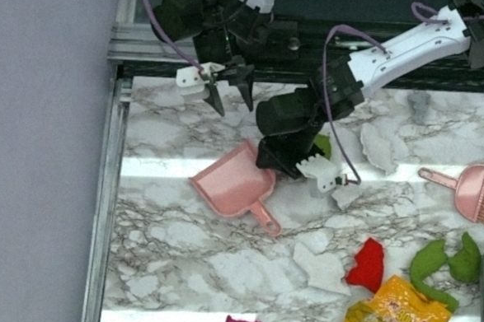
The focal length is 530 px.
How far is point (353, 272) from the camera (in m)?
0.994
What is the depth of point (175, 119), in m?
1.101
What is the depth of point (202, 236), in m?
1.029
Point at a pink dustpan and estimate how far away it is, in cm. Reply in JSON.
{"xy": [229, 174], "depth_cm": 106.4}
